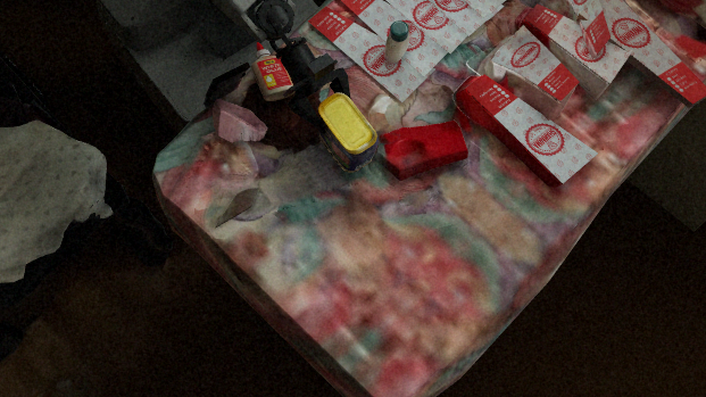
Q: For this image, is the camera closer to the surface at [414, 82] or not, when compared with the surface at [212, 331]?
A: yep
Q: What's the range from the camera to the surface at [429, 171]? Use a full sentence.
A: The surface at [429, 171] lies at roughly 1.6 m from the camera.
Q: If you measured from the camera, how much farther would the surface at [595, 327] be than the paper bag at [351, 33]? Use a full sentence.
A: The depth gap between the paper bag at [351, 33] and the farther surface at [595, 327] is 0.5 m.
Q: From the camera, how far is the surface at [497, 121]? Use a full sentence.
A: The camera is separated from the surface at [497, 121] by 1.6 m.
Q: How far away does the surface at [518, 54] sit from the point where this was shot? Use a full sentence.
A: The surface at [518, 54] sits 1.7 m from the camera.
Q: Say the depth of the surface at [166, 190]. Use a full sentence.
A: In camera coordinates, the surface at [166, 190] has a depth of 1.6 m.
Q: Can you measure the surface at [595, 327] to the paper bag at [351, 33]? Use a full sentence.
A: The actual distance between the surface at [595, 327] and the paper bag at [351, 33] is close to 1.1 m.
